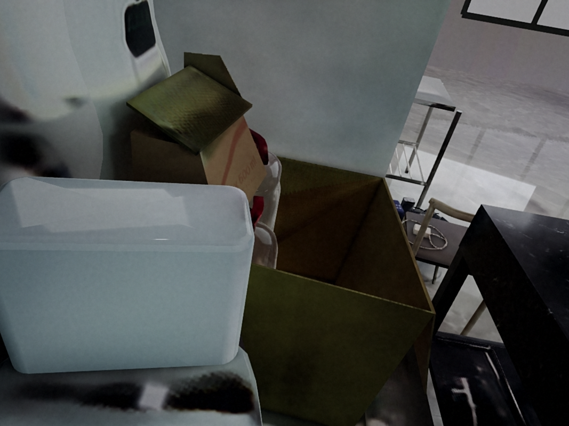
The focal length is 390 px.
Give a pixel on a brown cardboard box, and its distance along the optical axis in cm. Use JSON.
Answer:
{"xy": [179, 131], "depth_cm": 66.7}

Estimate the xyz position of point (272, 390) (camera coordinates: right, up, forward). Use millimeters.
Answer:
(-33, -462, 1014)

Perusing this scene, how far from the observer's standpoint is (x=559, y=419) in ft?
2.238

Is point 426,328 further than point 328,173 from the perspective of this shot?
No

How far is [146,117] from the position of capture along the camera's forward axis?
0.654 meters

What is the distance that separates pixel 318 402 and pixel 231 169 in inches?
25.40

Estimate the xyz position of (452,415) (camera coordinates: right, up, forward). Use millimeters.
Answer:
(458, -553, 1082)

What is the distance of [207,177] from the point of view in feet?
2.281

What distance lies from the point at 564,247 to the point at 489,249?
0.161 metres

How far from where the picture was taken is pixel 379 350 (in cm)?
88.3

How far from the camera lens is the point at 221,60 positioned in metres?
0.863

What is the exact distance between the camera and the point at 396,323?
836 mm

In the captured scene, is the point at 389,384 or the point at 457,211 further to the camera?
the point at 457,211

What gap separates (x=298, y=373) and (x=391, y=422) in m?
0.352

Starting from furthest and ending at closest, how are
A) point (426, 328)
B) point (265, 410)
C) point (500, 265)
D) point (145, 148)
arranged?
point (265, 410)
point (500, 265)
point (426, 328)
point (145, 148)

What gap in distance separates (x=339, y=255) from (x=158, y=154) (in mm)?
932

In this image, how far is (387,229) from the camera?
1.131 metres

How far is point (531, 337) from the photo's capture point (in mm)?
786
